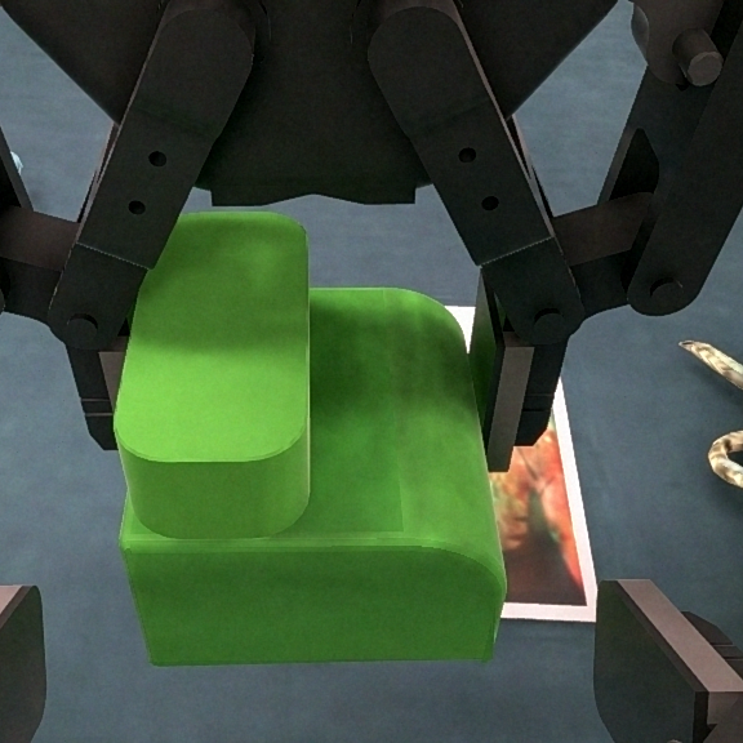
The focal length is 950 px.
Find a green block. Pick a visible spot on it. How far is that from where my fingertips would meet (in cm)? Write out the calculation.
Where the fingertips would meet: pixel (319, 624), depth: about 15.3 cm
Green block: pixel (351, 462), depth: about 15.8 cm
Ahead = object depth - fingertip depth = 15.8 - 15.3 = 0.5 cm
Right of the fingertips: about 0.5 cm
Down from the fingertips: about -2.6 cm
Total distance = sqrt(ahead^2 + right^2 + down^2) = sqrt(0.5^2 + 0.5^2 + (-2.6)^2) = 2.7 cm
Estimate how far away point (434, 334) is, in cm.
18.4
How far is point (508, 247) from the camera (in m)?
0.143
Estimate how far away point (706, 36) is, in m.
0.130
